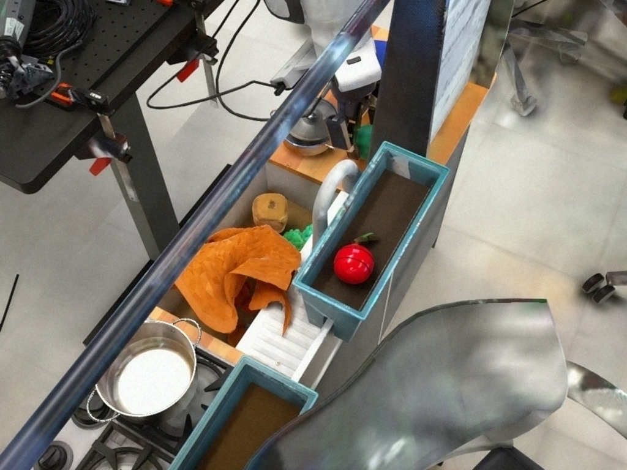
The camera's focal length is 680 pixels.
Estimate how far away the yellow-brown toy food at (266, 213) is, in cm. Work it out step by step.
True size ≈ 5.8 cm
Endpoints: (253, 213), (287, 213)
Size in pixels = 287 − 253 = 34 px
Depth = focal length × true size / size in pixels = 680 × 5.8 / 34 = 116.0 cm
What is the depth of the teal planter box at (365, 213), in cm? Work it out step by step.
True size ≈ 26.8 cm
Endpoints: (307, 316), (402, 148)
Size in pixels = √((402 − 307)² + (316 − 148)²) = 193 px
Depth = focal length × true size / size in pixels = 680 × 26.8 / 193 = 94.4 cm
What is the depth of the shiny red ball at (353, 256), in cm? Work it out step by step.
True size ≈ 4.6 cm
Endpoints: (338, 252), (373, 261)
Size in pixels = √((373 − 338)² + (261 − 252)²) = 36 px
Depth = focal length × true size / size in pixels = 680 × 4.6 / 36 = 86.9 cm
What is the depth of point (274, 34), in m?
2.188
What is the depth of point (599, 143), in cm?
193.9
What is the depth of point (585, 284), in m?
1.639
